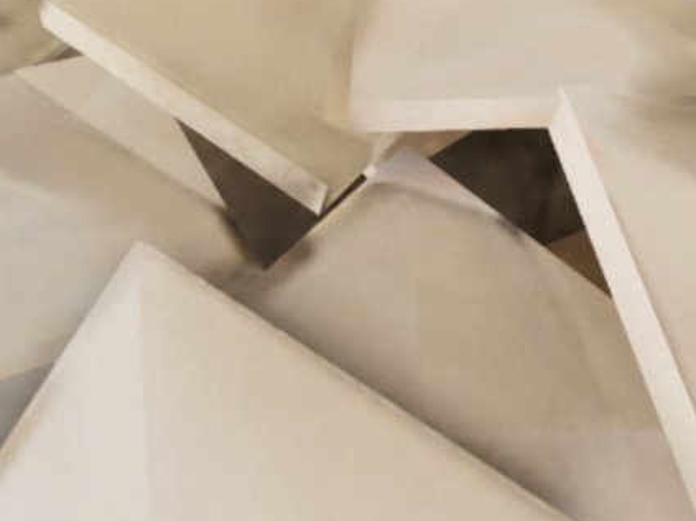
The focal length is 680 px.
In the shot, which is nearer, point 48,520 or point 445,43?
point 48,520

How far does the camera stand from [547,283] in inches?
4.31

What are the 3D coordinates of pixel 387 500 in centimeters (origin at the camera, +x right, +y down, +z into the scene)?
(0.4, 2.8, 8.2)

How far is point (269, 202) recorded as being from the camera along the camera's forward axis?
0.507ft

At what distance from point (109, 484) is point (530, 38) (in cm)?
9.2

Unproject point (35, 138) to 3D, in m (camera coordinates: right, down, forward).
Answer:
(-0.064, -0.025, 0.132)

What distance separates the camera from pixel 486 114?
4.16 inches

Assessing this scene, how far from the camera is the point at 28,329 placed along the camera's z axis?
10.7 cm

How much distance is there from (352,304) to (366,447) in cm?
2.7

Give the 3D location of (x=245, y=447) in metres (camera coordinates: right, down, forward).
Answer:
(-0.013, 0.023, 0.086)

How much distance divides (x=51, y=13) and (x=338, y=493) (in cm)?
9.1

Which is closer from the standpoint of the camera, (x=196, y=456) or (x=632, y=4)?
(x=196, y=456)

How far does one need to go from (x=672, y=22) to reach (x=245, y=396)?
92 mm

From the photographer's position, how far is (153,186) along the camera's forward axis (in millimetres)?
129

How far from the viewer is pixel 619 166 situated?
10.0 cm

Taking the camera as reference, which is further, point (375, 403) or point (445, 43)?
point (445, 43)

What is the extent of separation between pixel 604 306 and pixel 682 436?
22 mm

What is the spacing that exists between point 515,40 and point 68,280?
8.6cm

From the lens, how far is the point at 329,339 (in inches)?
4.09

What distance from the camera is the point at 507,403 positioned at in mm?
99

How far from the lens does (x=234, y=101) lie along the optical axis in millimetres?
106
